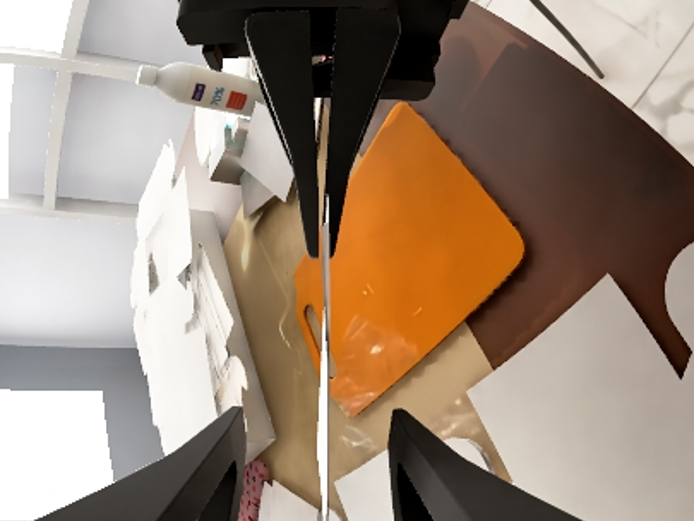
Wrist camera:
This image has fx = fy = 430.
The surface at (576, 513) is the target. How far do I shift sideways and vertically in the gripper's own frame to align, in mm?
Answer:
right by 142 mm and down by 113 mm
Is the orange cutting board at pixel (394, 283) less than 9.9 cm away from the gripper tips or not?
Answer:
no
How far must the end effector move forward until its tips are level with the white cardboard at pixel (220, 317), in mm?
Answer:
284 mm
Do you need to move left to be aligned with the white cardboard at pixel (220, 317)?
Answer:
yes
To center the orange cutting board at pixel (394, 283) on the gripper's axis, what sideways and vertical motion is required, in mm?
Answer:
right by 57 mm and down by 47 mm
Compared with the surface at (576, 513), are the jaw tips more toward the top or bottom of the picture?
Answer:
top
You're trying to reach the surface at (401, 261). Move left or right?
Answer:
right
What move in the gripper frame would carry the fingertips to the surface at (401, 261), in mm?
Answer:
right by 61 mm, down by 29 mm and forward by 213 mm
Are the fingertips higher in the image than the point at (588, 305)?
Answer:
no
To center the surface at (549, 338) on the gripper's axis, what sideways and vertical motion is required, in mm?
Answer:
right by 127 mm and down by 34 mm
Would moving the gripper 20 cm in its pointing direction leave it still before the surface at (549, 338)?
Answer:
no
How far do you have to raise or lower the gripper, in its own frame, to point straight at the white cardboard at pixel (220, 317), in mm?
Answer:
down by 114 mm
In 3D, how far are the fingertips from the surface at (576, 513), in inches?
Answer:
7.3 in
